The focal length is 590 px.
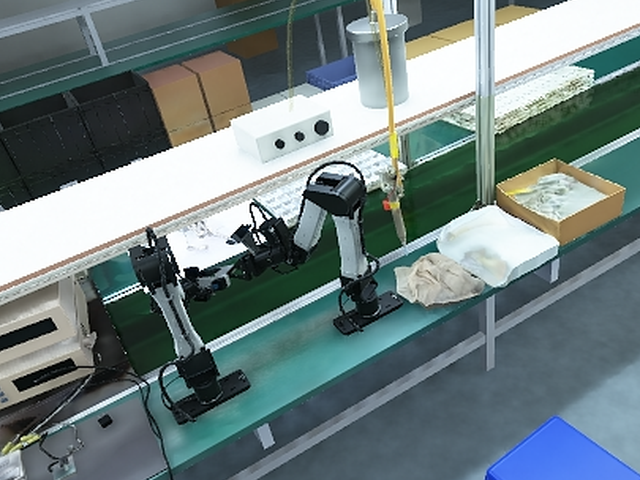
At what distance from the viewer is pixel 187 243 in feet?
6.92

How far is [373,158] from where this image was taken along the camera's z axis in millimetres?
2338

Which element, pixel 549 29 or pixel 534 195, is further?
pixel 549 29

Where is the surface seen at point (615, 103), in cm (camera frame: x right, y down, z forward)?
(123.6, -56.8, 245.7)

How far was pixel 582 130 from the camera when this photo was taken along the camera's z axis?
231.3 cm

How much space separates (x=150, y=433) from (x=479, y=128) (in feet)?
4.17

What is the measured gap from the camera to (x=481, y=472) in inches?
78.06

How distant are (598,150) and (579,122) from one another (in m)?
0.27

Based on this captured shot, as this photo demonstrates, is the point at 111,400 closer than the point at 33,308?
No

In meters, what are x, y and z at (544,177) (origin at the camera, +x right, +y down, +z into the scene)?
(0.751, -0.207, 1.956)

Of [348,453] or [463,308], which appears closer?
[463,308]

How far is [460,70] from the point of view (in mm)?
1910

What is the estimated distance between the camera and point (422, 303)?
1.60m

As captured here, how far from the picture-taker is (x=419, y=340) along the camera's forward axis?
256.9cm

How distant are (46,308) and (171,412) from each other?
0.39 m

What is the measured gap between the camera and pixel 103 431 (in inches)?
56.42

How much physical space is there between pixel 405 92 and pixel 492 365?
1210 millimetres
